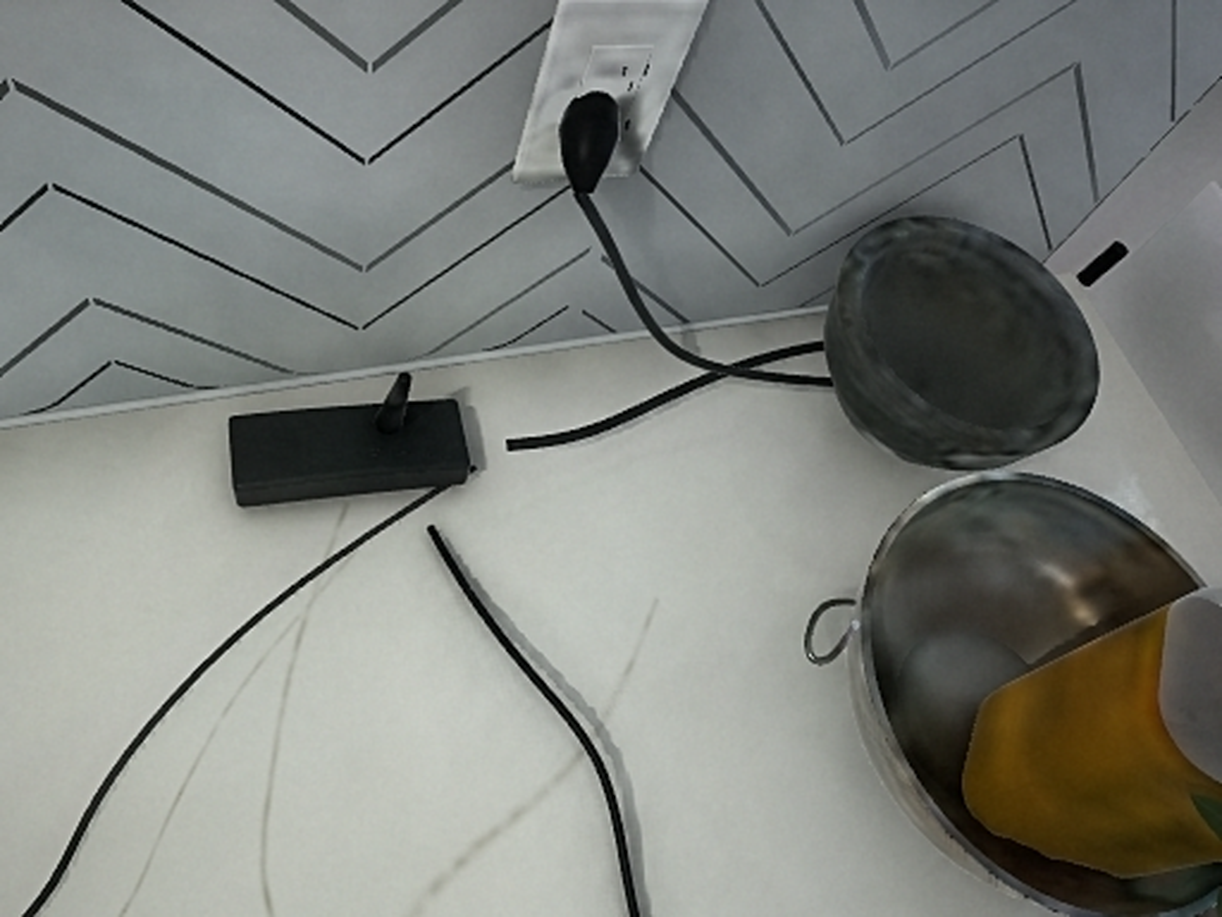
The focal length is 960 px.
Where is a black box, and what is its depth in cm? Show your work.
Location: (437, 447)
Edges: (229, 450), (462, 425)
Apparent size = sqrt((462 - 229)^2 + (450 - 425)^2) = 234 px
True size: about 14.5 cm
Distance = focal length * true size / apparent size = 960 * 14.5 / 234 = 59.5 cm
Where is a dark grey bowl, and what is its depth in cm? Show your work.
Location: (939, 361)
Edges: (828, 306), (1097, 395)
Apparent size = sqrt((1097 - 828)^2 + (395 - 306)^2) = 283 px
True size: about 19.7 cm
Distance = focal length * true size / apparent size = 960 * 19.7 / 283 = 66.8 cm
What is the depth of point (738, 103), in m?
0.557
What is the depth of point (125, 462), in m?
0.606
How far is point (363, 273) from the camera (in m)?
0.585
